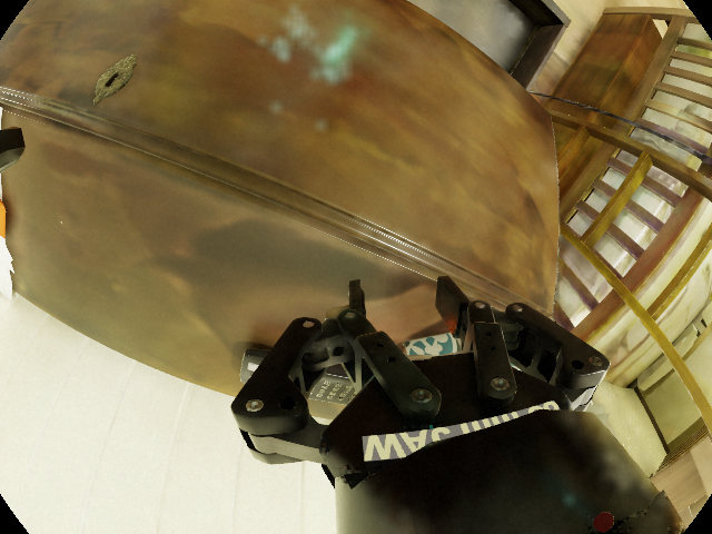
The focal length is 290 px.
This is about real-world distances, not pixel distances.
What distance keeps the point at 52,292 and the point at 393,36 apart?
0.49m

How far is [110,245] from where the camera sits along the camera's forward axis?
188 millimetres

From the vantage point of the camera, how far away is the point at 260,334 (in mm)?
256

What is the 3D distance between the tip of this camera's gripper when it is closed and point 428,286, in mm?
69

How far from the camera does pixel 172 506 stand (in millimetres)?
194

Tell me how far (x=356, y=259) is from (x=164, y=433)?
0.31 meters

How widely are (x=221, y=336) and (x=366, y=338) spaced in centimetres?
20.8

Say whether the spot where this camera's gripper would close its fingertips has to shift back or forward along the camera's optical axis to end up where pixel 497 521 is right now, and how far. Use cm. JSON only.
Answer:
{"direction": "back", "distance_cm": 14.9}

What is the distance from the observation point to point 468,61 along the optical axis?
286mm

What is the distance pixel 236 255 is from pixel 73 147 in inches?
6.63

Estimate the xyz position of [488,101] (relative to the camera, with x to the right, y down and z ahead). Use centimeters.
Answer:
(15.9, -19.8, 28.5)

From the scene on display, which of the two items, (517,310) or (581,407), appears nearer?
(581,407)

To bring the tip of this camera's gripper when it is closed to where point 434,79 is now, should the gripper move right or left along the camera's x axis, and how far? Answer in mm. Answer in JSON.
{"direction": "right", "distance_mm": 56}

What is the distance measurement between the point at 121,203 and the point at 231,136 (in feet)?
0.34

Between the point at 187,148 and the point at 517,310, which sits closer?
the point at 517,310

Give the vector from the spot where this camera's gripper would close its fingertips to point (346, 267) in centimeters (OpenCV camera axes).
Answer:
(-3.3, -1.4, 4.3)

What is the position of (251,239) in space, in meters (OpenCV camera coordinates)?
(-0.074, -0.019, 0.198)

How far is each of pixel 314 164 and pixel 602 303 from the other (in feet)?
2.70

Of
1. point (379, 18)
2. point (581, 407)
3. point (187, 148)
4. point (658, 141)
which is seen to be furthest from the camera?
point (658, 141)

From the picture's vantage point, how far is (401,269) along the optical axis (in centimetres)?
22.3

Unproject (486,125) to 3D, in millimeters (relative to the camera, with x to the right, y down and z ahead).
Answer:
(145, -157, 274)

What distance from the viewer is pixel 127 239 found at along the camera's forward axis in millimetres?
187

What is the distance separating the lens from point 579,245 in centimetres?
64.1

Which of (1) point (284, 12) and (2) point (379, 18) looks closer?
(1) point (284, 12)

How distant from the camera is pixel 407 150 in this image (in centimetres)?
22.3

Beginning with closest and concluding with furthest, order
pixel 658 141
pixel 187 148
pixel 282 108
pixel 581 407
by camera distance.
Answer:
pixel 581 407 < pixel 187 148 < pixel 282 108 < pixel 658 141

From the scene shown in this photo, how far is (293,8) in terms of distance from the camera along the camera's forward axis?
0.20 metres
